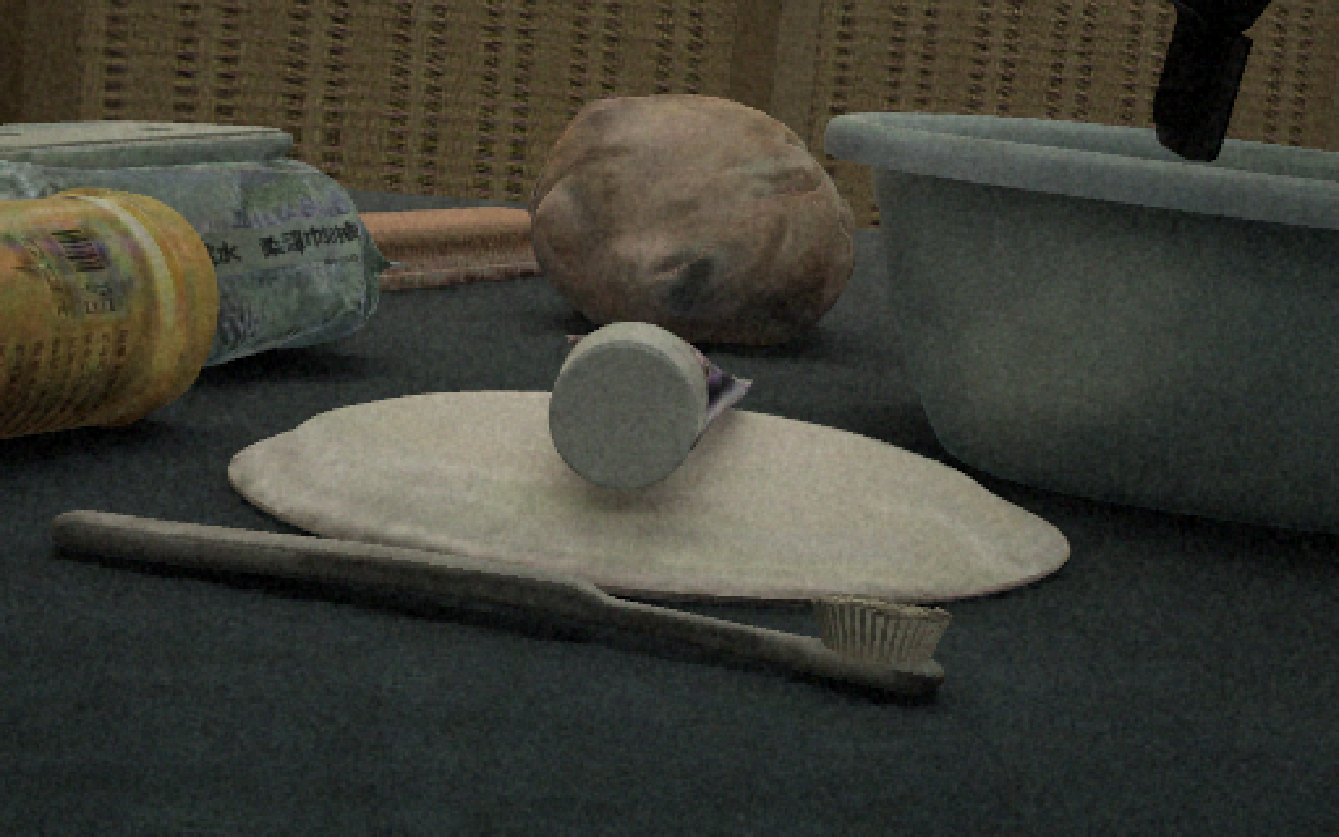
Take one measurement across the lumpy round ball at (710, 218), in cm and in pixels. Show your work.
Real size ≈ 12.5 cm
Endpoints: (528, 211), (855, 225)
Size in the image = √((855 - 528)² + (225 - 211)²) = 327 px
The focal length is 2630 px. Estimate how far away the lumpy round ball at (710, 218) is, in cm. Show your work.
Distance from the camera = focal length × real size / size in the image = 2630 × 12.5 / 327 = 100.5 cm
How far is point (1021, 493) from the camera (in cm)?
73.3
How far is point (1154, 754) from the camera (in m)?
0.48
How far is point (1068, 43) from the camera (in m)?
2.02
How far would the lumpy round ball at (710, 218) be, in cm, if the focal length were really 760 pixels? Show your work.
Distance from the camera = focal length × real size / size in the image = 760 × 12.5 / 327 = 29.1 cm
